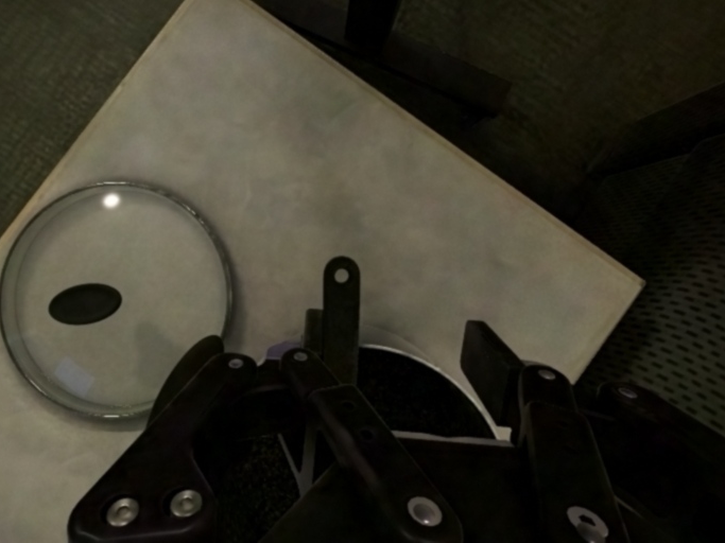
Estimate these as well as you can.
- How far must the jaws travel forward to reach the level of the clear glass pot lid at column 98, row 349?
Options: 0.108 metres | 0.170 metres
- 0.170 metres
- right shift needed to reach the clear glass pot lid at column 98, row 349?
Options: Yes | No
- No
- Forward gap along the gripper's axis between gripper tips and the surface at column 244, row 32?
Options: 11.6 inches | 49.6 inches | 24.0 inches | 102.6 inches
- 11.6 inches
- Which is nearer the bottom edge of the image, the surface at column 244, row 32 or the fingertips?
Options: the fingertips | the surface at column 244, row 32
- the fingertips
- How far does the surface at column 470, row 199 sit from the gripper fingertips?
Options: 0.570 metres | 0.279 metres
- 0.279 metres
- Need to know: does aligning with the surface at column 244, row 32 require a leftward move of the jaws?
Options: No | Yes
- Yes
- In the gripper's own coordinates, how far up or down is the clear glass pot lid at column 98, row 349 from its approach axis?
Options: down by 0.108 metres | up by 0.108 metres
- down by 0.108 metres
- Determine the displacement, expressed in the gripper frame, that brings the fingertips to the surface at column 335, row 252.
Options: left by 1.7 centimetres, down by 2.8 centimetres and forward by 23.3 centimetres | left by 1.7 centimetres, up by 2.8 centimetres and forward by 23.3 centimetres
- left by 1.7 centimetres, down by 2.8 centimetres and forward by 23.3 centimetres
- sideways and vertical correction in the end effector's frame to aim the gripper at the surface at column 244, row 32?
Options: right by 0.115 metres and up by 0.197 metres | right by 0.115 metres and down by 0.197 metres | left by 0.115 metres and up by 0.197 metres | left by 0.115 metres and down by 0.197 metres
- left by 0.115 metres and up by 0.197 metres
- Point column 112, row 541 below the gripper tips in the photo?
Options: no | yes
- yes
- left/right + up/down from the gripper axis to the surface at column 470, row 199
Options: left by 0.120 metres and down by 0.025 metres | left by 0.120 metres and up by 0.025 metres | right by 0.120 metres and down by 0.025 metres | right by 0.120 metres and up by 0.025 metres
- right by 0.120 metres and up by 0.025 metres
